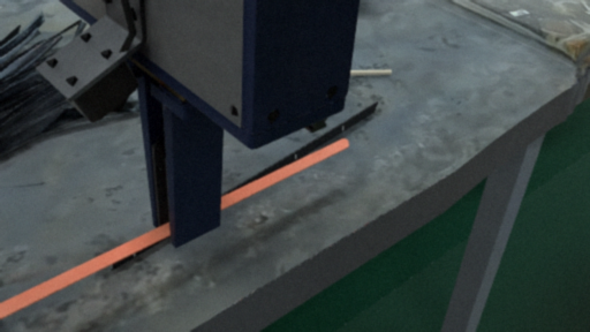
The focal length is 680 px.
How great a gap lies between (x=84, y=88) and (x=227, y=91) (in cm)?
5.8

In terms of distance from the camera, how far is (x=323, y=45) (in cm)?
22.0

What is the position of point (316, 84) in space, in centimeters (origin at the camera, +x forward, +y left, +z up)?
(22.7, -0.7, 2.7)

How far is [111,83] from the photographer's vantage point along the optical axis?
9.90 inches

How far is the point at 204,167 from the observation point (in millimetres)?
309

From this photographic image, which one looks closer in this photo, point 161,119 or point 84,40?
point 84,40

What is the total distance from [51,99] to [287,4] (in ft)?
0.93

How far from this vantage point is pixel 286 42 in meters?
0.21

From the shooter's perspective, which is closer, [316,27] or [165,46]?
[316,27]

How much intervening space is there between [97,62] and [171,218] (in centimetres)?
9.4

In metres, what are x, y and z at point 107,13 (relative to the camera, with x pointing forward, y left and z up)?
(0.264, 0.073, 0.060)

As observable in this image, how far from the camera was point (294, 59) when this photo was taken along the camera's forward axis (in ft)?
0.70

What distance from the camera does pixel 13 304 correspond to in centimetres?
29.0

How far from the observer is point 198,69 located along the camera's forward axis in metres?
0.23

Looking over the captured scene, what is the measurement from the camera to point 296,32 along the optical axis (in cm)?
20.8

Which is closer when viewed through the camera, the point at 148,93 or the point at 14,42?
the point at 148,93

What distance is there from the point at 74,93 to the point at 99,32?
31 millimetres
